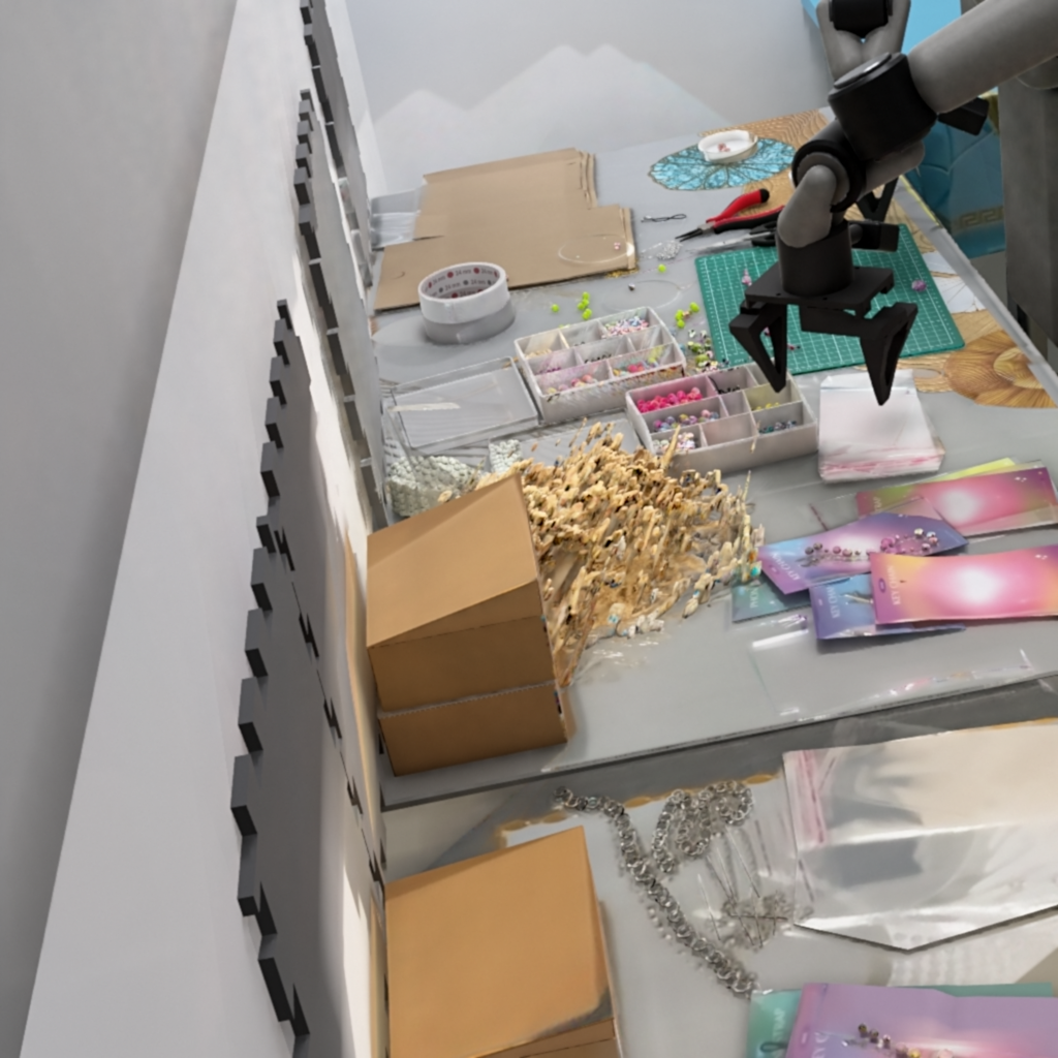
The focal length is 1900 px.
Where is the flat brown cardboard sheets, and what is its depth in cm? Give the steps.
Position in the image: (518, 227)
Opposite edges: (412, 239), (619, 204)
Apparent span = √((619 - 412)² + (239 - 204)²) = 210 px
Actual span ≈ 23.7 cm
Distance = focal length · actual span / apparent span = 1900 · 23.7 / 210 = 214.4 cm
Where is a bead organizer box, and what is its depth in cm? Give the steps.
Position in the image: (612, 397)
Opposite edges: (528, 382), (677, 344)
Apparent span = √((677 - 528)² + (382 - 344)²) = 154 px
Actual span ≈ 14.4 cm
Distance = focal length · actual span / apparent span = 1900 · 14.4 / 154 = 177.7 cm
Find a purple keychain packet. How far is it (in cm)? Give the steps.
Position in the image: (877, 535)
Opposite edges: (764, 572), (947, 523)
Apparent span = √((947 - 764)² + (572 - 523)²) = 189 px
Actual span ≈ 15.0 cm
Distance = focal length · actual span / apparent span = 1900 · 15.0 / 189 = 150.8 cm
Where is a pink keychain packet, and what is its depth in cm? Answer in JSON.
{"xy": [911, 579], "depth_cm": 138.1}
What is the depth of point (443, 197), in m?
2.247
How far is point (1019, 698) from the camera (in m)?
1.261
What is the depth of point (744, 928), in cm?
111.9
